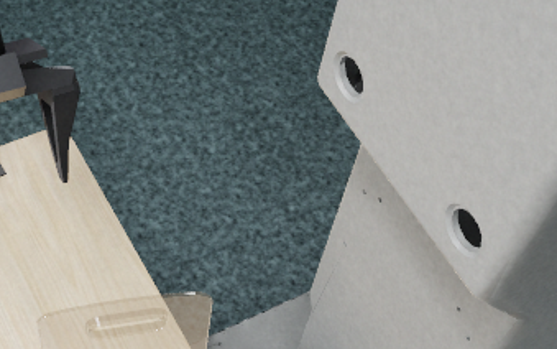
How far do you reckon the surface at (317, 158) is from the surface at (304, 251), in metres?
Approximately 0.195 m

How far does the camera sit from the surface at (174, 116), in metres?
Approximately 1.910 m

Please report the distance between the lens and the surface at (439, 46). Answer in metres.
Approximately 0.554 m

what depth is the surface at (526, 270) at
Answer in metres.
Approximately 0.599 m

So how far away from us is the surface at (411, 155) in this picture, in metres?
Approximately 0.616 m

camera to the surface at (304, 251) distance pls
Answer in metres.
Approximately 1.786 m

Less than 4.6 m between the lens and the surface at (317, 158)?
Yes

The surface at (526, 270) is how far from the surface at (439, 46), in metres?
Approximately 0.138 m

